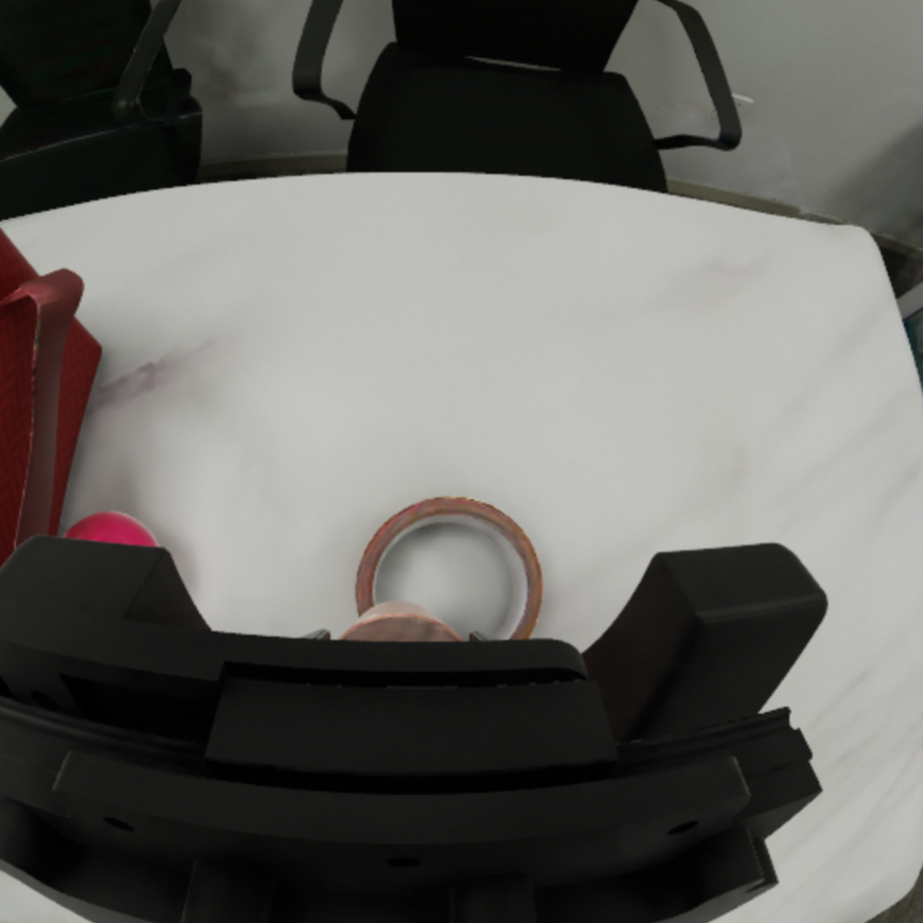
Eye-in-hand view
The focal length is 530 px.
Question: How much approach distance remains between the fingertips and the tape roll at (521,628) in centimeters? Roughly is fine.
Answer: 7 cm.

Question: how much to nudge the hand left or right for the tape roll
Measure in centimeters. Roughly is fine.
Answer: Right: 6 cm.

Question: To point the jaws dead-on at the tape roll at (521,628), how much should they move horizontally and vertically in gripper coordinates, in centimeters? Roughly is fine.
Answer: Right: 6 cm, down: 7 cm.

